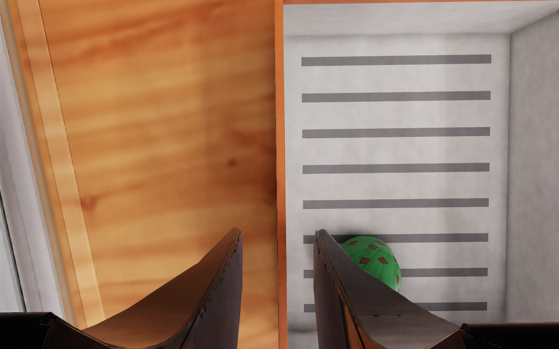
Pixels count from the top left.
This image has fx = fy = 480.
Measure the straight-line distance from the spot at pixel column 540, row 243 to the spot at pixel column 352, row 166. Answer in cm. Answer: It comes to 8.1 centimeters.
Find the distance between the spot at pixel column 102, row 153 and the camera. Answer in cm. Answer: Close to 22.3 centimeters.
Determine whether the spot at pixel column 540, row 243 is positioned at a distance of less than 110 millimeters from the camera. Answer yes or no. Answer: no
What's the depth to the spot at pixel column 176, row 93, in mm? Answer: That's 221 millimeters.
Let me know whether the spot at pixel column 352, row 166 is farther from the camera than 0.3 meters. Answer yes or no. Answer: no
